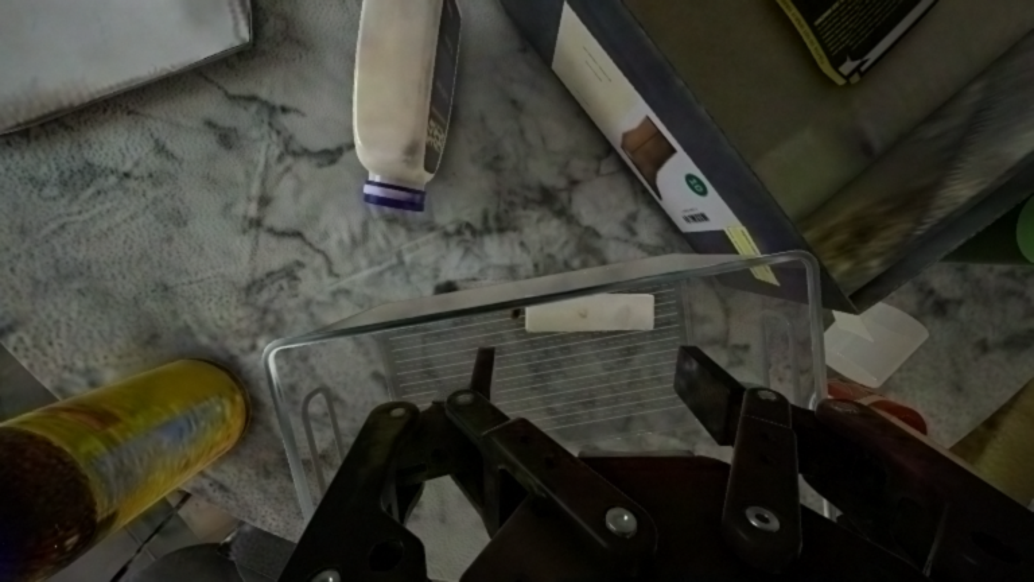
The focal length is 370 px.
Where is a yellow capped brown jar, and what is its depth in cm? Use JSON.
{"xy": [107, 430], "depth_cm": 19.8}
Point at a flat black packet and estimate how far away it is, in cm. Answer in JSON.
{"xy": [902, 16], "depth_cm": 26.1}
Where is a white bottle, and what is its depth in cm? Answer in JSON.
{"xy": [407, 142], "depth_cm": 21.2}
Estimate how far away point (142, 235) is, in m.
0.279
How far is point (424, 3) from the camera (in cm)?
19.6
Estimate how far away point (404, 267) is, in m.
0.285
